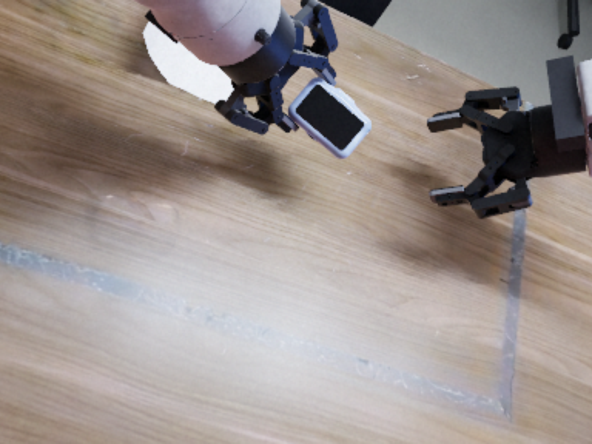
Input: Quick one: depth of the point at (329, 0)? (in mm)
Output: 1200
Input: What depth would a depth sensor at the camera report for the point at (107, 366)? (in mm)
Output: 628
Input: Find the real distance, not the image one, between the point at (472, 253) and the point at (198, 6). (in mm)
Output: 501
